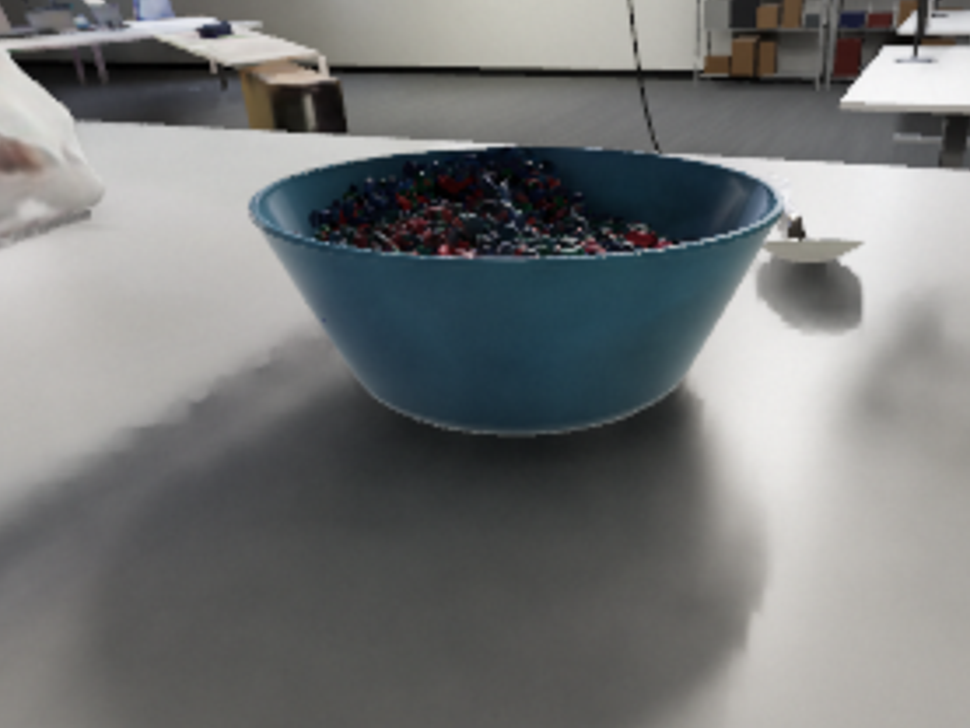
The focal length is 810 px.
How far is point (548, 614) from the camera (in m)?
0.190
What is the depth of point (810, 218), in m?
0.467
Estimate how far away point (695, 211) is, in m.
0.322
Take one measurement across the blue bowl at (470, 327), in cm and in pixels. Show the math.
Real size ≈ 12.7 cm
Edges: (297, 290), (735, 290)
Apparent size = 735 - 297 = 438 px
